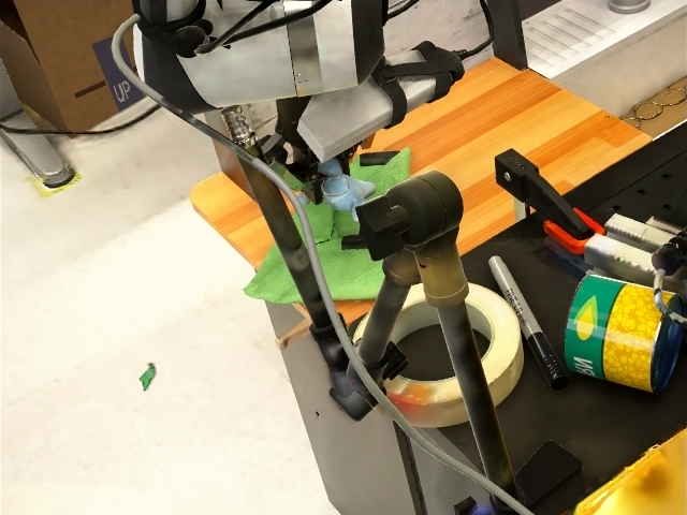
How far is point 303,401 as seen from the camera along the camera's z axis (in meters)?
1.513

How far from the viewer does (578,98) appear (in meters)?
1.289

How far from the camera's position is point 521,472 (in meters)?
0.731

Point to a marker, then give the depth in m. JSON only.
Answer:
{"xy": [550, 357], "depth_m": 0.789}

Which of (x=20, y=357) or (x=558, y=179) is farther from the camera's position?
(x=20, y=357)

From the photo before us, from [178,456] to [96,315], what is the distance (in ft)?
1.270

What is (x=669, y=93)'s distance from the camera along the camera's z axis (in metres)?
1.432

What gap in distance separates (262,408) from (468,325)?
1235 millimetres

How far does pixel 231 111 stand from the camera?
2.221ft

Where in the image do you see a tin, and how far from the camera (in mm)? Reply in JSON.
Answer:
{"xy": [612, 314], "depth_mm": 741}

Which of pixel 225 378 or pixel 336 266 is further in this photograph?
pixel 225 378

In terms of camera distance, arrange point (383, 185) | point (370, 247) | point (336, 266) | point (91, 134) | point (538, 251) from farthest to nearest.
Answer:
1. point (91, 134)
2. point (383, 185)
3. point (336, 266)
4. point (538, 251)
5. point (370, 247)

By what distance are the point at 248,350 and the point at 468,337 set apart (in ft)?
4.356

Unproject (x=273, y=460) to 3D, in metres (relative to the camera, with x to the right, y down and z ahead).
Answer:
(-0.102, 0.295, 1.751)

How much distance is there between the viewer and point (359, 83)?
885 millimetres

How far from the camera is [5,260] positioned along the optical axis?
2.246m

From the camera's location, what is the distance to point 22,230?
7.576ft

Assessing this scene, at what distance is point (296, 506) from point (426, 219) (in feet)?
3.846

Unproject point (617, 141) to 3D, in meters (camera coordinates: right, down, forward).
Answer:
(0.277, -0.118, 1.220)
